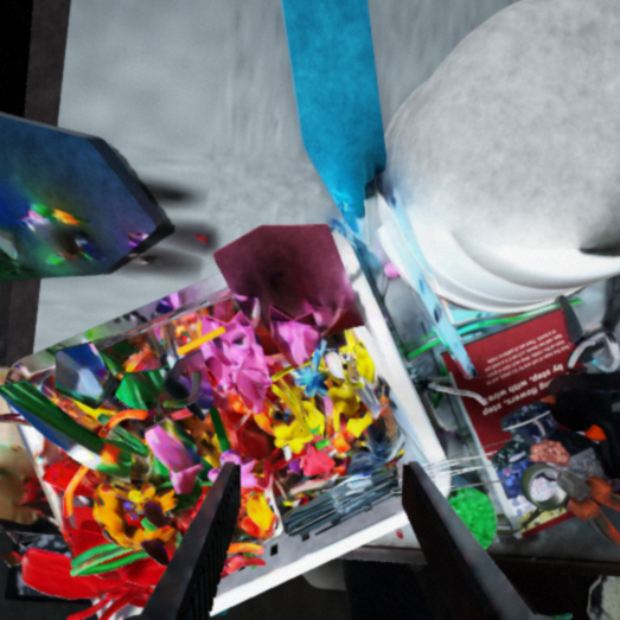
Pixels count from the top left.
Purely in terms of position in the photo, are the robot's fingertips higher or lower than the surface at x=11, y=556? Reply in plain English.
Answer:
The robot's fingertips are higher in the photo.
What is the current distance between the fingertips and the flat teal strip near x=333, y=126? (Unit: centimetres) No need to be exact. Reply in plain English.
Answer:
Distance from the claw tips to the flat teal strip near x=333, y=126 is estimated at 36 cm.
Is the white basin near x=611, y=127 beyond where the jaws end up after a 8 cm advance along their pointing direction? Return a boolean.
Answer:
true
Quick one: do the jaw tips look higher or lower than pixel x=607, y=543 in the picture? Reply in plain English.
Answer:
In the picture, the jaw tips appear higher than pixel x=607, y=543.
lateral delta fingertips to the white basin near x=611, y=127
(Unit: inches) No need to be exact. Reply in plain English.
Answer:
Measured left/right from the fingertips, the white basin near x=611, y=127 sits 10 in to the right.
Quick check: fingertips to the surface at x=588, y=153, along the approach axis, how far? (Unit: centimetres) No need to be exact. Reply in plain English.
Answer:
Along the gripper's pointing direction, the surface at x=588, y=153 lies ahead of the fingertips by 12 cm.
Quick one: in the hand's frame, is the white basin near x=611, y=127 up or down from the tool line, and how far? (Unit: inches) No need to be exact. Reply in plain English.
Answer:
The up/down move of the end effector in its own frame that lines it up with the white basin near x=611, y=127 is 9 in up.
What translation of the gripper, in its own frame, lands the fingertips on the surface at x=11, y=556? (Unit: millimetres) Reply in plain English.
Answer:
The fingertips will meet the surface at x=11, y=556 after a gripper-frame move of 293 mm to the left, 172 mm down and 121 mm forward.
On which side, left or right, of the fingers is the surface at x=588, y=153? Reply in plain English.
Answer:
Horizontally, the surface at x=588, y=153 is offset from the gripper to the right.
